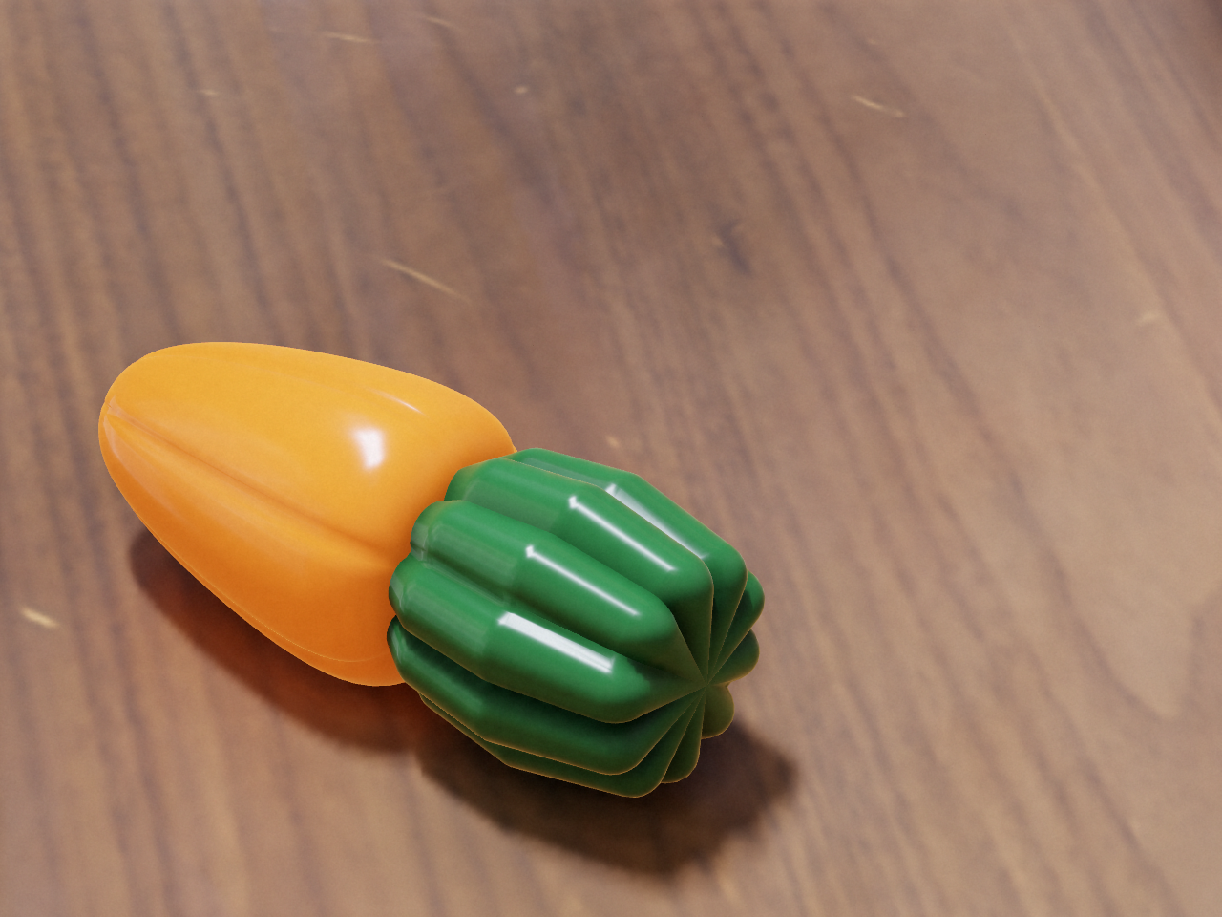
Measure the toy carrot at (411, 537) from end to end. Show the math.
Real size ≈ 9.2 cm
Edges: (111, 385), (733, 701)
Size in the image = sqrt((733 - 111)^2 + (701 - 385)^2) = 698 px
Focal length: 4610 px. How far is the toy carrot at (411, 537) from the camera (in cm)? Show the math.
Distance from the camera = focal length * real size / size in the image = 4610 * 9.2 / 698 = 60.8 cm
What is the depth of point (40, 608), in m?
0.597
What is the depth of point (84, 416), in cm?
63.3
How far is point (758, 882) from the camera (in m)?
0.562
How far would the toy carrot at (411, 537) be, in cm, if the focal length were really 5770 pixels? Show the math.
Distance from the camera = focal length * real size / size in the image = 5770 * 9.2 / 698 = 76.1 cm
